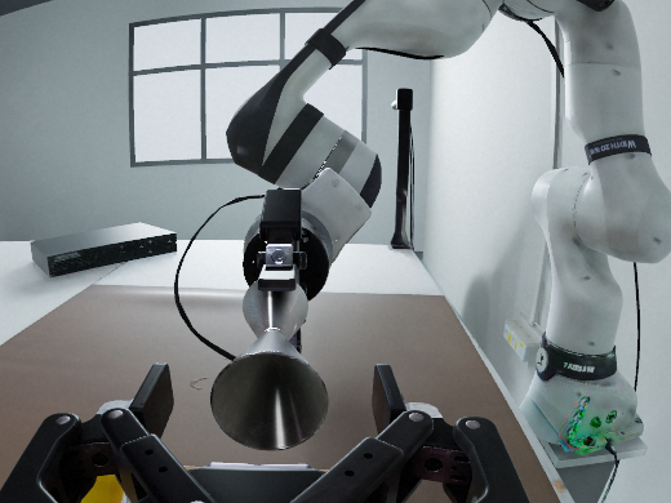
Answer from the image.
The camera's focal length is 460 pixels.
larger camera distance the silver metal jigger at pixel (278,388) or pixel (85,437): silver metal jigger at pixel (278,388)
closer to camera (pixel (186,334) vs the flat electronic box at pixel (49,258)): pixel (186,334)
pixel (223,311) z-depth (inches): 32.1
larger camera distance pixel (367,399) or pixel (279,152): pixel (367,399)
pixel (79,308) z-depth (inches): 31.4
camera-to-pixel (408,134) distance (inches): 50.7
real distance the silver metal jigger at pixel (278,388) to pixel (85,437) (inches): 4.0
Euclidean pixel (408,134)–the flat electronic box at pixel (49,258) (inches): 40.7
